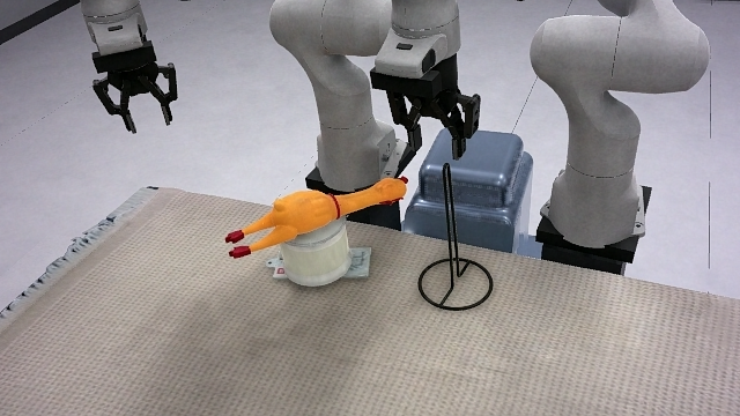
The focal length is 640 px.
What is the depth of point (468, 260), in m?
1.16
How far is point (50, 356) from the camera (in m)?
1.07
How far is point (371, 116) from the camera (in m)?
1.29
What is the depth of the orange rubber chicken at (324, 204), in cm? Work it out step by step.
True size ~ 33.2 cm
Opposite edges: (225, 239), (405, 177)
Size in pixels = sqrt((405 - 225)**2 + (239 - 177)**2) = 190 px
Depth = focal length * true size / size in pixels = 640 * 33.2 / 190 = 111.8 cm
